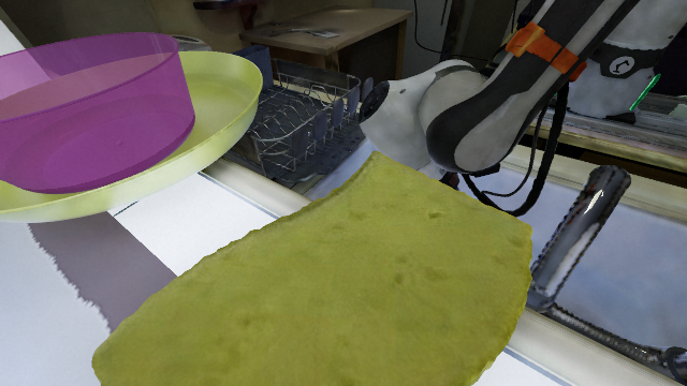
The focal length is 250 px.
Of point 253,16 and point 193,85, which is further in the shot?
point 253,16

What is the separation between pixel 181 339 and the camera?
65mm

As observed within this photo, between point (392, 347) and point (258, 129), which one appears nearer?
point (392, 347)

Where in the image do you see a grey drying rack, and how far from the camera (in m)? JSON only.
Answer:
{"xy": [317, 127], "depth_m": 0.449}

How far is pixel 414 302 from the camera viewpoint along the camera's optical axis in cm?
6.7

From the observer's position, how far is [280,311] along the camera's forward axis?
69mm

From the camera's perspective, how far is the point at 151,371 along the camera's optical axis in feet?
0.20

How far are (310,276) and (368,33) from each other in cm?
159.2

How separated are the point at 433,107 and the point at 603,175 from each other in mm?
177

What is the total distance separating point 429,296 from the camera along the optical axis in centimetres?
6.8

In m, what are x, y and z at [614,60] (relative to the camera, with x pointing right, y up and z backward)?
(0.564, 0.276, -0.514)

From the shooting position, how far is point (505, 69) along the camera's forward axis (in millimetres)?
238

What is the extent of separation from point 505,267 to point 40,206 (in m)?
0.17

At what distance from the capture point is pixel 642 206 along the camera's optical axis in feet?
1.55

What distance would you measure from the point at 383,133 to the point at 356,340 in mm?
327

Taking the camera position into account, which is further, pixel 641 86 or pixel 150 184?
pixel 641 86

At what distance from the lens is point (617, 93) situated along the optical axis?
54.3 centimetres

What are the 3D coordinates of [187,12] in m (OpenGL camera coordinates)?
(-0.736, 0.852, -1.163)

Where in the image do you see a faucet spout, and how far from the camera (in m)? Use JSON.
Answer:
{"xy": [554, 267], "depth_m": 0.199}
